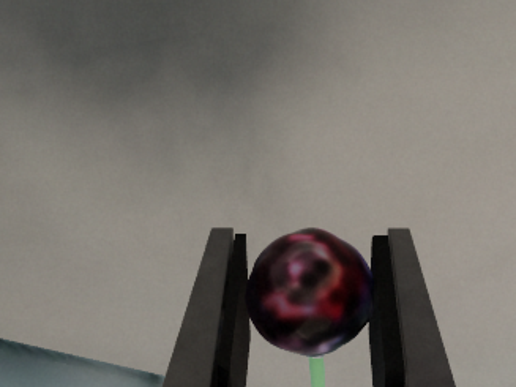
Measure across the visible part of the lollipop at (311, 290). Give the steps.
Real span ≈ 2.3 cm
Endpoints: (277, 347), (343, 240)
Span in the image = √((343 − 277)² + (347 − 240)²) = 126 px
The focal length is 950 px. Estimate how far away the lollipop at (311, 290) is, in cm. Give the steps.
Depth = focal length × real span / span in the image = 950 × 2.3 / 126 = 17.3 cm
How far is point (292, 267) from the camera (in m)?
0.165
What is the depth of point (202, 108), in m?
0.228
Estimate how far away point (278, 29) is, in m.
0.212
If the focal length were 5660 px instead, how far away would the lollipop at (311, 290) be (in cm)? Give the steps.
Depth = focal length × real span / span in the image = 5660 × 2.3 / 126 = 103.3 cm
